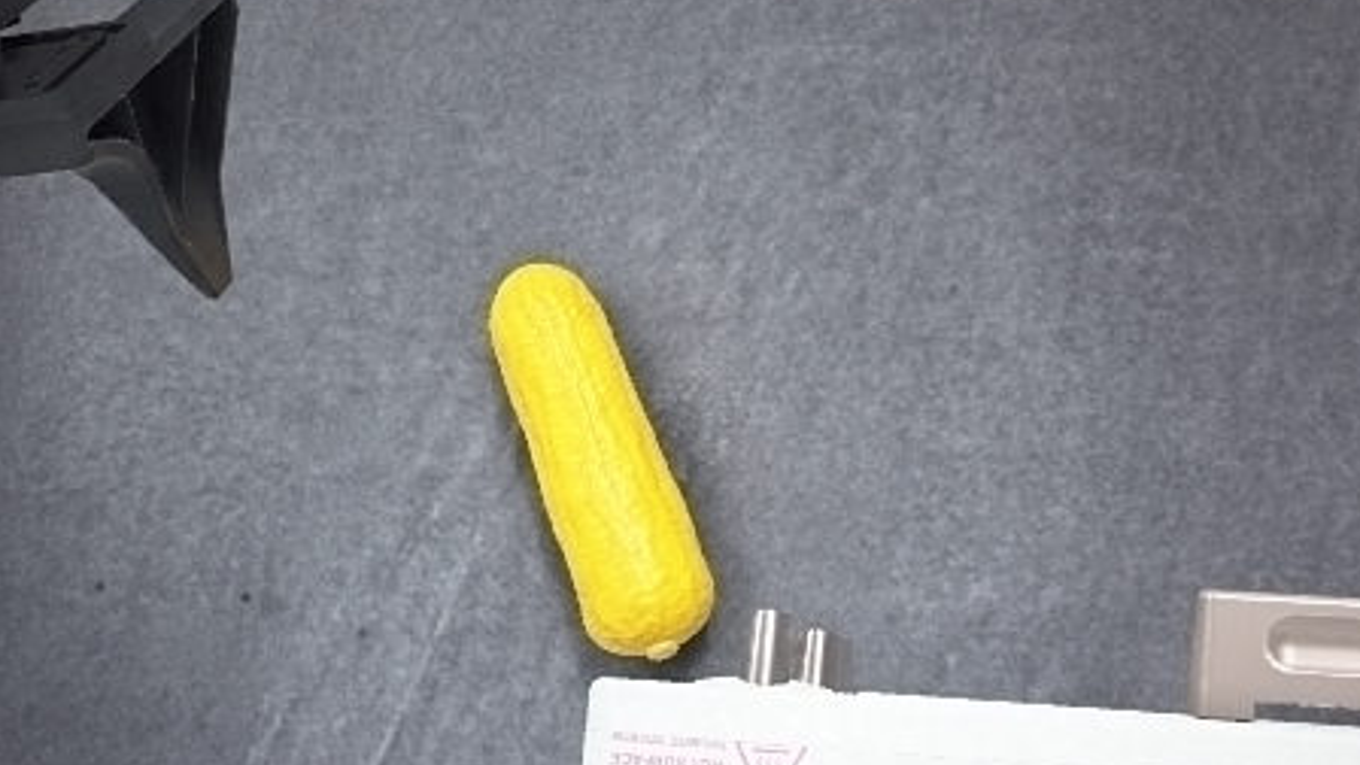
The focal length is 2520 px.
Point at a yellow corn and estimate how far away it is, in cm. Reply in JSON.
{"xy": [663, 596], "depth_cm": 76.9}
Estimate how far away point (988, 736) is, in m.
0.578
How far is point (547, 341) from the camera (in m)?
0.786
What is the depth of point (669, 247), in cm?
81.9
